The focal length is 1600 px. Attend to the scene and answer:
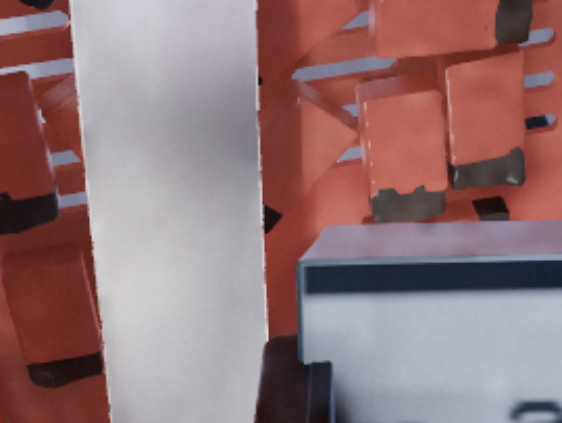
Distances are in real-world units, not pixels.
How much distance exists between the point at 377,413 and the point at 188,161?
9.41 inches

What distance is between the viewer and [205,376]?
0.420 metres

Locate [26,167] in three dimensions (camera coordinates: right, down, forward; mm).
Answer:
(-67, -12, 427)

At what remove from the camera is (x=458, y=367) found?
0.150 m

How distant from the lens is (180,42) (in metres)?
0.367

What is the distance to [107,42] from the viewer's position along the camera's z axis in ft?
1.197

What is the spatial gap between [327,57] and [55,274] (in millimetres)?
97

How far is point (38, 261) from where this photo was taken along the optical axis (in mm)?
448

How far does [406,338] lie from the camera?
5.90 inches

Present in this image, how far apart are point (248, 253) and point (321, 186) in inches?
2.41

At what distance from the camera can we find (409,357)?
150 mm

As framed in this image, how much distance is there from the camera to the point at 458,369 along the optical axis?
5.89 inches

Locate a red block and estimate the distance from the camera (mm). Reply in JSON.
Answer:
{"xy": [490, 109], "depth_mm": 436}

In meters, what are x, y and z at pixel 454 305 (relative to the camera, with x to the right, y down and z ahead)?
(0.016, 0.009, 0.150)
